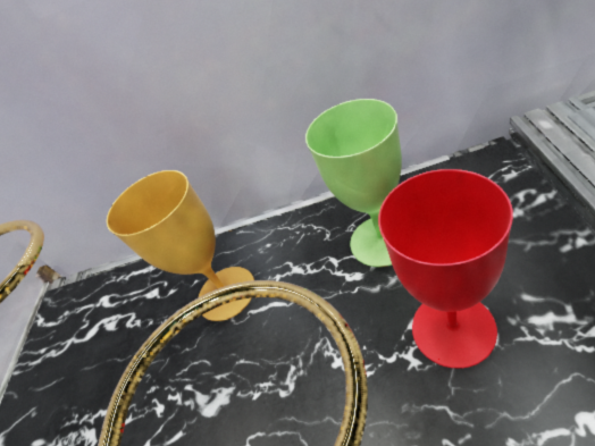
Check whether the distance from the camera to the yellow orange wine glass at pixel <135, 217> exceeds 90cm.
Nope.

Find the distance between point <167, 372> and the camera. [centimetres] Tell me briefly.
Somewhere near 44.7cm.

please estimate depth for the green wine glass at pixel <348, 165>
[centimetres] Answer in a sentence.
I'd estimate 33.4cm.

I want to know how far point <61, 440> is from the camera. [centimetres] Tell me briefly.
43.4cm.

